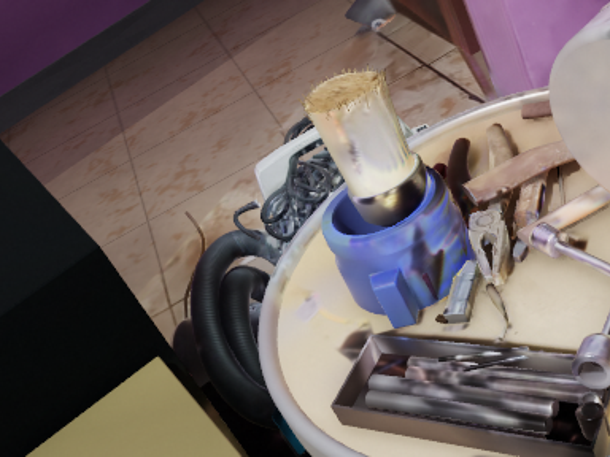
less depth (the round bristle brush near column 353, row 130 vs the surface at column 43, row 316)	The round bristle brush near column 353, row 130
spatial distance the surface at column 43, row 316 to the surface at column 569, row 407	0.480 m
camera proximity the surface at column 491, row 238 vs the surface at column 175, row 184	The surface at column 491, row 238
